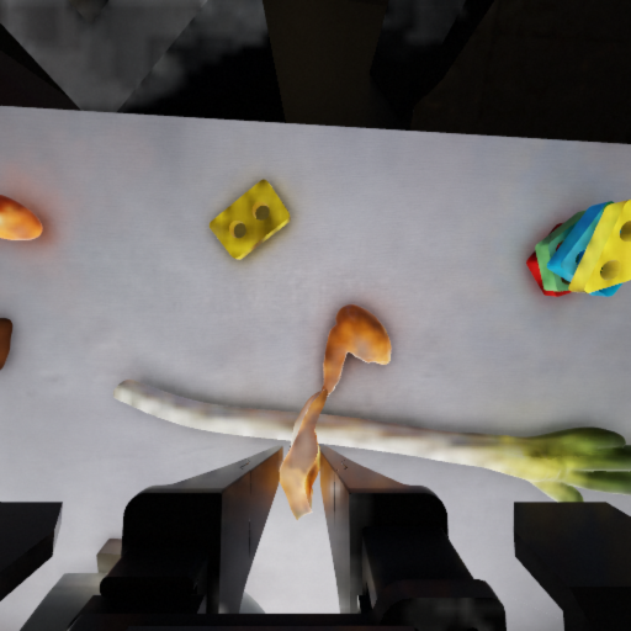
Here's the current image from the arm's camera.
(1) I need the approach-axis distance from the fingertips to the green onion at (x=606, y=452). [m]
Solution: 0.038 m more.
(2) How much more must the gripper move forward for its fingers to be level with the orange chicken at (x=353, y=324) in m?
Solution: The orange chicken at (x=353, y=324) is 0.006 m ahead.
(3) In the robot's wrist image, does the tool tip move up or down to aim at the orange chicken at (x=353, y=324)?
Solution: Up, in its own frame.
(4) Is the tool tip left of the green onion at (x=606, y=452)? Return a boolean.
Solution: true
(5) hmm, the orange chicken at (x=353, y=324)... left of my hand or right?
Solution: Easy: right.
